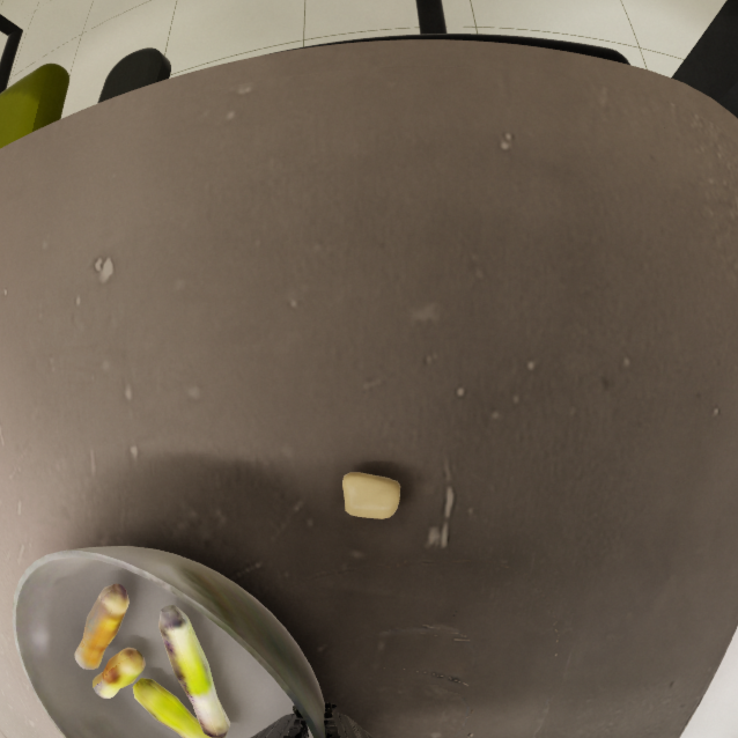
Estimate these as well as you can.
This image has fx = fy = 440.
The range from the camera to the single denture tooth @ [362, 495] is 8.2 cm.
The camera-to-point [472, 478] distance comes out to 8.3 cm.
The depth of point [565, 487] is 8.0 cm.
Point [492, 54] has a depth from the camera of 8.2 cm.
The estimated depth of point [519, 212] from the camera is 8.2 cm.
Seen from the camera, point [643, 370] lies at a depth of 7.8 cm.
